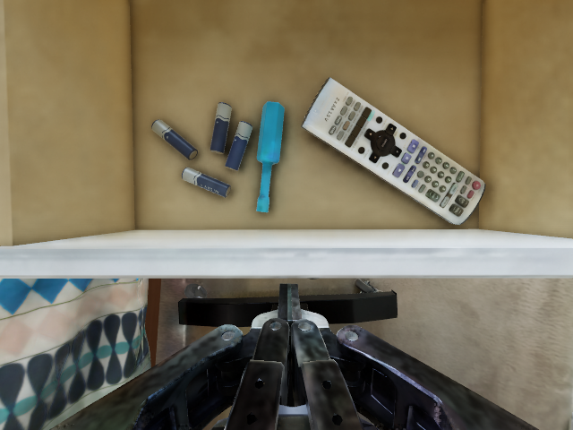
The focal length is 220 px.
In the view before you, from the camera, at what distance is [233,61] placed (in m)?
0.23

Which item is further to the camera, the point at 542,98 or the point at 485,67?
the point at 485,67

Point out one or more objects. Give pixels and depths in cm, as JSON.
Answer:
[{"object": "silver remote control", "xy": [349, 124], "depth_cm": 20.0}, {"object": "large battery", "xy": [235, 158], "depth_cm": 22.0}]

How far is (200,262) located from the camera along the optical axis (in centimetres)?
12.1

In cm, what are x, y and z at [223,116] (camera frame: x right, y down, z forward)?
(-6.3, -9.9, 21.8)

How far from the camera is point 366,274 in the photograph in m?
0.12

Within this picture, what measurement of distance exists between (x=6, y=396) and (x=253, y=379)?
313mm

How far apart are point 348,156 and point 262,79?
0.405ft

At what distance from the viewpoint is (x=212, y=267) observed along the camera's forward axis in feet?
0.40

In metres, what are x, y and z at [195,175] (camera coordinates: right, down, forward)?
(-0.092, -0.040, 0.220)

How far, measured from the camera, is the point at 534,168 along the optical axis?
0.18 meters

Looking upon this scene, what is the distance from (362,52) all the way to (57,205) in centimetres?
30.3

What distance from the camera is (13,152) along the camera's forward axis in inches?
5.20

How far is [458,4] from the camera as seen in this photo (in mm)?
226

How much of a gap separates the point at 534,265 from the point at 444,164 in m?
0.12

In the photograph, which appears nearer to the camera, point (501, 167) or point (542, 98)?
point (542, 98)

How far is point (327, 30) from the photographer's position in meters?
0.23

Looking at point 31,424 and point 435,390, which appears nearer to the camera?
point 435,390
